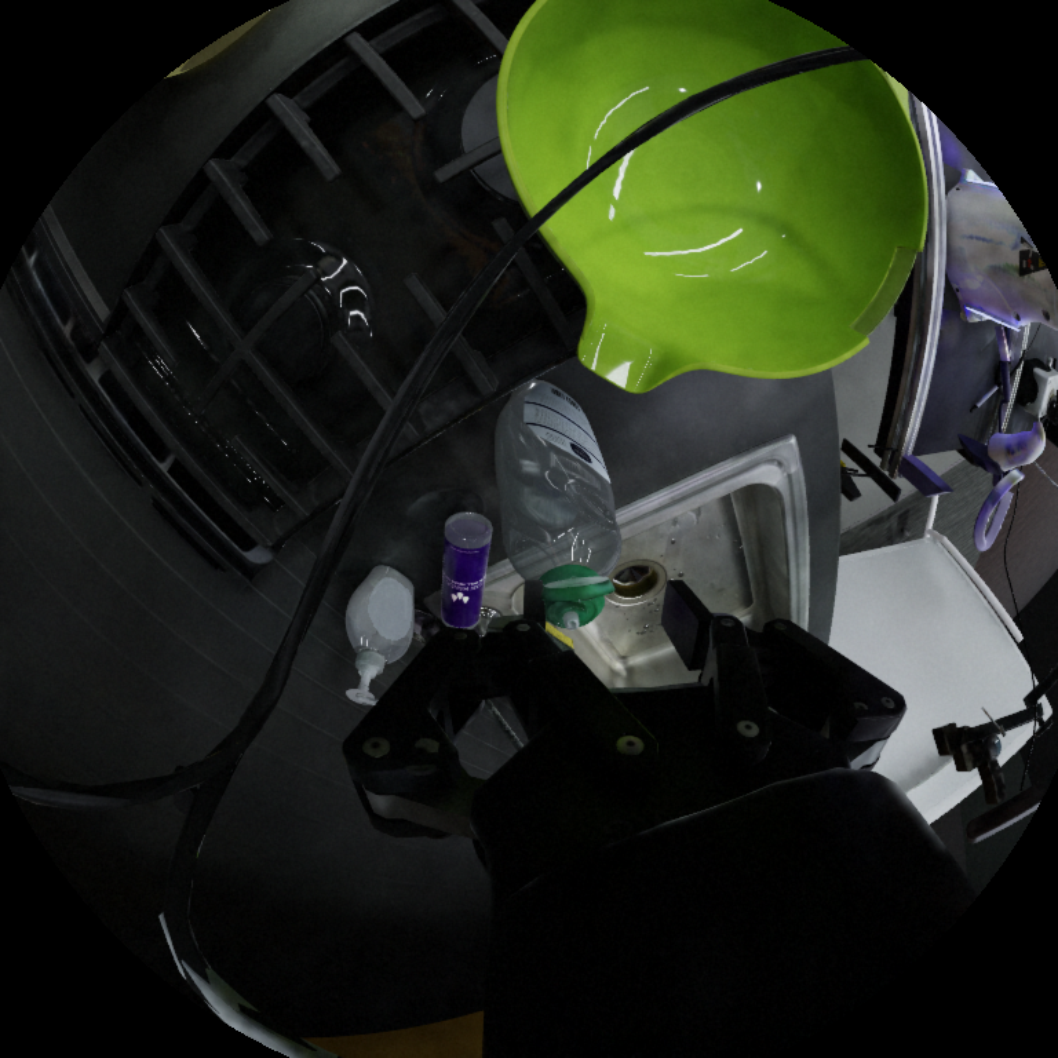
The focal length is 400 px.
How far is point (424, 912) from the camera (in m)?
0.30
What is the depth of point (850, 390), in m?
1.13
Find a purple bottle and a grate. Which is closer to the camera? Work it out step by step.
Purple bottle: at (458, 555), depth ≈ 38.3 cm
Grate: at (116, 356), depth ≈ 17.4 cm
Depths: 17.4 < 38.3
Answer: grate
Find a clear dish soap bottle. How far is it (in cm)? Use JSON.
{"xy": [568, 506], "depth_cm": 18.1}
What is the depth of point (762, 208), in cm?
14.1
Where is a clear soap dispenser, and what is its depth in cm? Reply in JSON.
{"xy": [385, 621], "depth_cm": 40.3}
